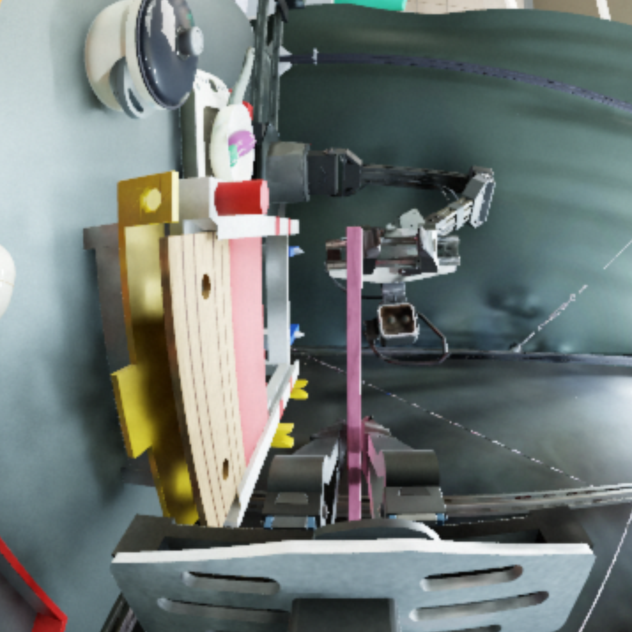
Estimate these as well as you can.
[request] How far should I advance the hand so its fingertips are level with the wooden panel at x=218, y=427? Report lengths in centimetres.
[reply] 6.1
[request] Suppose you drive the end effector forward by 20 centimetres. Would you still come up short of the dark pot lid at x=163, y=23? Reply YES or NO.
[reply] NO
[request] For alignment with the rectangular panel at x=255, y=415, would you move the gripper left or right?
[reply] left
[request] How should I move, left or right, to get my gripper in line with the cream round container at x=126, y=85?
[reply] left
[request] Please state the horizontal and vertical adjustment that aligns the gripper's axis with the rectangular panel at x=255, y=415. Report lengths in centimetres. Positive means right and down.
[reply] [-9.8, 6.9]
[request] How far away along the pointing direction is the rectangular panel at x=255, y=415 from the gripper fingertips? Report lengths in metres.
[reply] 0.168
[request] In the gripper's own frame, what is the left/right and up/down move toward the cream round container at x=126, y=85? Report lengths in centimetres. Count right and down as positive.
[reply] [-16.5, -22.8]
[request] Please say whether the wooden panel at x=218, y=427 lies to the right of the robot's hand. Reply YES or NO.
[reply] NO
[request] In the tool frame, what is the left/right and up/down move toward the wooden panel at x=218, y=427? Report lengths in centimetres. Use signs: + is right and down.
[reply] [-9.8, 3.0]
